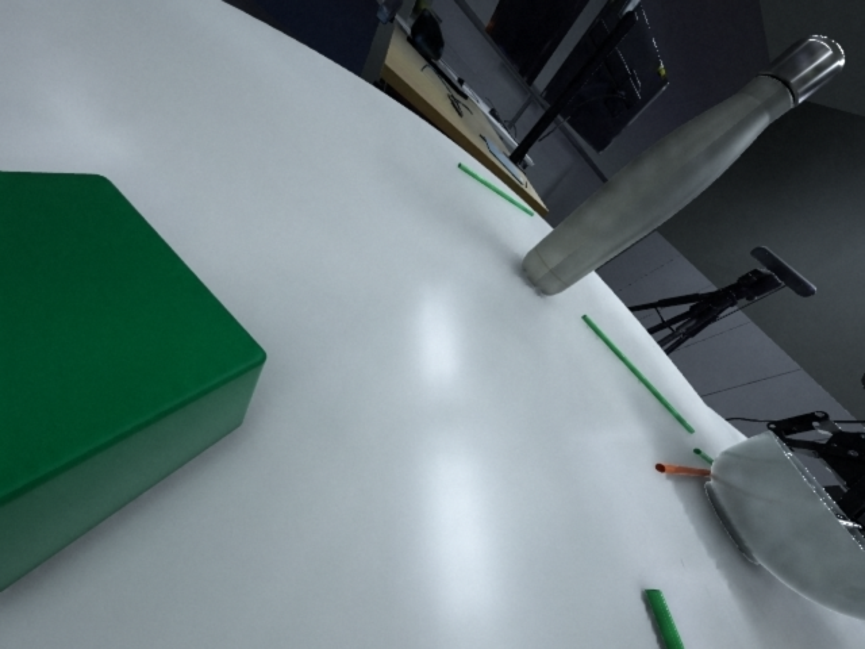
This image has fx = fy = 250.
What's the camera depth reading for the grey metal bottle near (621,208), in cm? Return JSON. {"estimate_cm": 24.5}
Before I pick it up, is the grey metal bottle near (621,208) wider than 10 cm? Return JSON. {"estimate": false}
